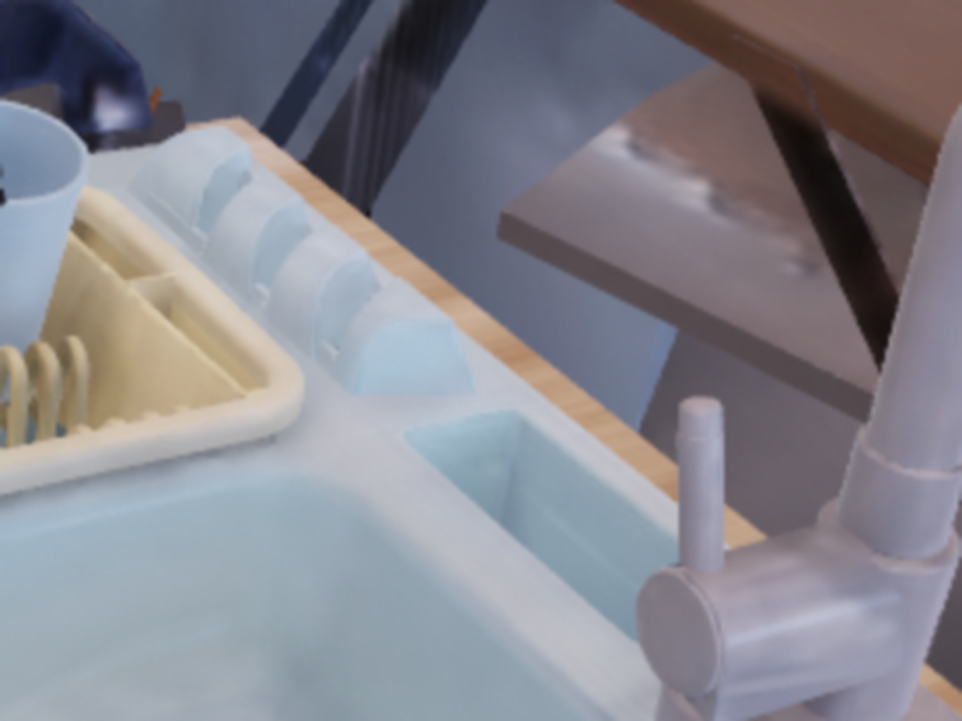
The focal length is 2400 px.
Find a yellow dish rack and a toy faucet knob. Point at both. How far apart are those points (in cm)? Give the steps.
Yellow dish rack: at (106, 358), depth ≈ 60.6 cm
Toy faucet knob: at (690, 628), depth ≈ 43.8 cm
Offset in the image plane ≈ 13.3 cm
Depth offset = 60.6 - 43.8 = 16.8 cm
Straight-line distance = √(offset in the image plane² + depth offset²) = √(13.3² + 16.8²) = 21.4 cm
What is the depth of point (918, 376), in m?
0.437
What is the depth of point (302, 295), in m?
0.596
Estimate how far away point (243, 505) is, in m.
0.555
